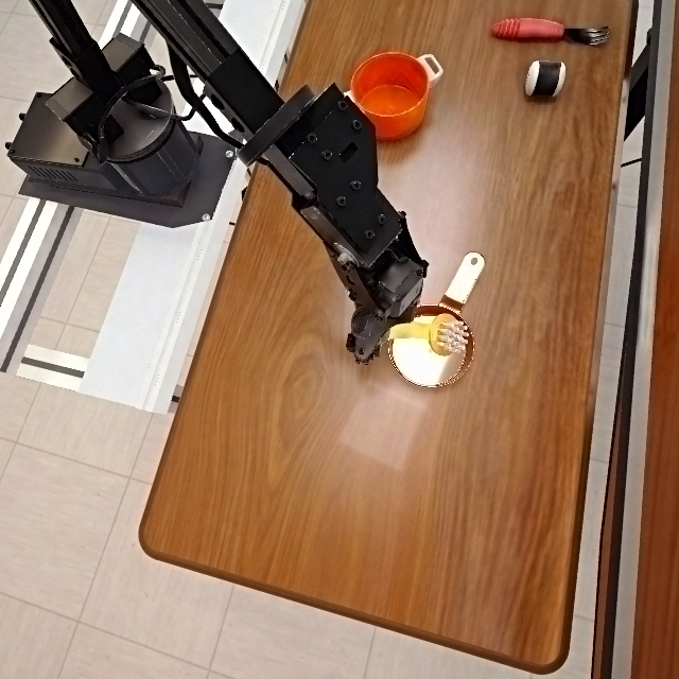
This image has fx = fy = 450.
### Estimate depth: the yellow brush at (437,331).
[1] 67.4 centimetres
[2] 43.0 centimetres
[2]

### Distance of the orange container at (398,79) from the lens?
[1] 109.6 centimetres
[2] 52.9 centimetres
[2]

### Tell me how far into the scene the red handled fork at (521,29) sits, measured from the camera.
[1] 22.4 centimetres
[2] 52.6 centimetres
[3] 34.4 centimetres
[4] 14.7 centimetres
[2]

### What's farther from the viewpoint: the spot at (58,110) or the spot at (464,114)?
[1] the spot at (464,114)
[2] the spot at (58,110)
[1]

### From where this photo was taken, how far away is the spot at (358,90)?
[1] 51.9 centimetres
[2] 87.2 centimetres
[1]

